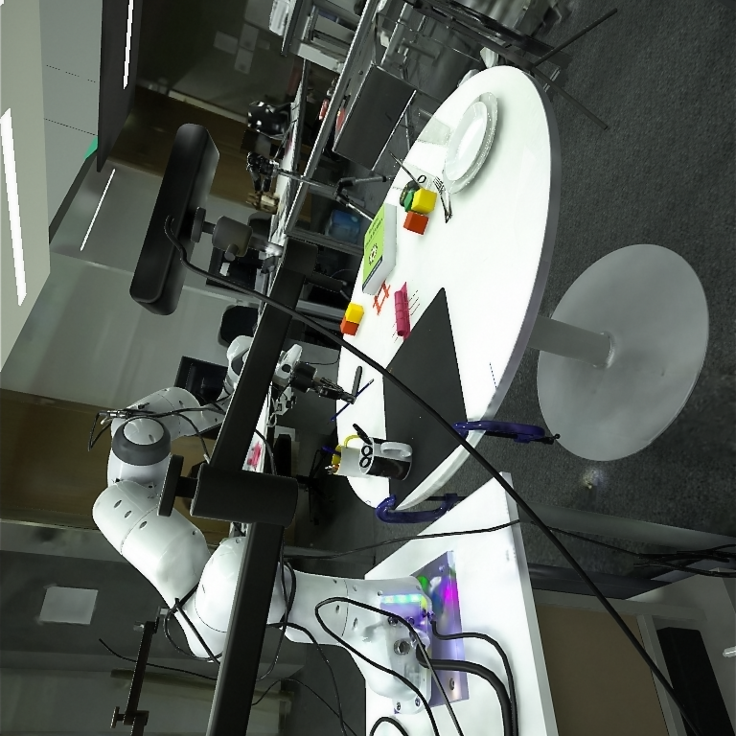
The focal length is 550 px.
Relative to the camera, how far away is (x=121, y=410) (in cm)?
108.5

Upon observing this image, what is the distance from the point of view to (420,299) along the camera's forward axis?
57.93 inches

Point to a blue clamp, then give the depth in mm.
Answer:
(530, 430), 1053 mm

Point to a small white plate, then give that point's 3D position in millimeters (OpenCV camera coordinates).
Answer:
(469, 137), at (251, -573, 1368)

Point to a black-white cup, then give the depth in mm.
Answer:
(396,462), 1269 mm

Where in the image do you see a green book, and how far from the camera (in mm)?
(382, 232), 1775 mm

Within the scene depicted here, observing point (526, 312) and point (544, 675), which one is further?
point (526, 312)

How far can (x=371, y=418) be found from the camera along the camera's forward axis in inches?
63.71

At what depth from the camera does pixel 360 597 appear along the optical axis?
0.955 metres

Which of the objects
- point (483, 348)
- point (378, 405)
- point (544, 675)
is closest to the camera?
point (544, 675)

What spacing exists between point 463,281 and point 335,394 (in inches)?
17.30

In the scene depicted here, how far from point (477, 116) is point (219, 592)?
1189 mm

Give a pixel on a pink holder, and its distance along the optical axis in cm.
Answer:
[402, 304], 154.9 cm

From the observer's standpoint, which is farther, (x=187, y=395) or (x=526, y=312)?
(x=187, y=395)

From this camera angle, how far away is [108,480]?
3.433 ft

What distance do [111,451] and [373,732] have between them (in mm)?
745

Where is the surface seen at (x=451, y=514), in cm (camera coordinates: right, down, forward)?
(15.6, 27.2, 102.5)

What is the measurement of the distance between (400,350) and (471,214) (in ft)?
1.365

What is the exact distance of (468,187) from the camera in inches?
52.98

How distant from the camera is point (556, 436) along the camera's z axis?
1143mm

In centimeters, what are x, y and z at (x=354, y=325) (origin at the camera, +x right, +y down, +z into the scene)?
(-4.9, -15.0, 194.1)

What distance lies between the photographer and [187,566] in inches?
36.59
